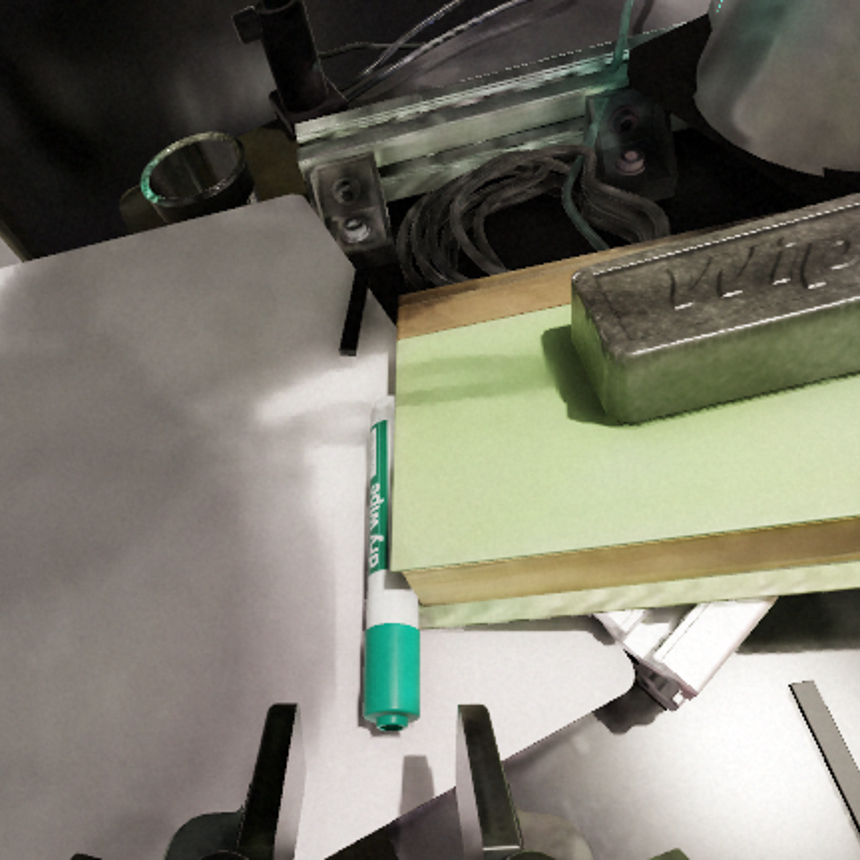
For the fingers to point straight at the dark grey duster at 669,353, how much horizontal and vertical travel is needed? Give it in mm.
80 mm right; 78 mm up

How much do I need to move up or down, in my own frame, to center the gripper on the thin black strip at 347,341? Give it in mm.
69 mm up

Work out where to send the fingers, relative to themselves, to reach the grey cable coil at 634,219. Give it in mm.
129 mm right; 124 mm up; 219 mm forward

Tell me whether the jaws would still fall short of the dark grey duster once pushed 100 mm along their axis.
No

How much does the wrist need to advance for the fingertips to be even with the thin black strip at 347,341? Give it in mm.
159 mm

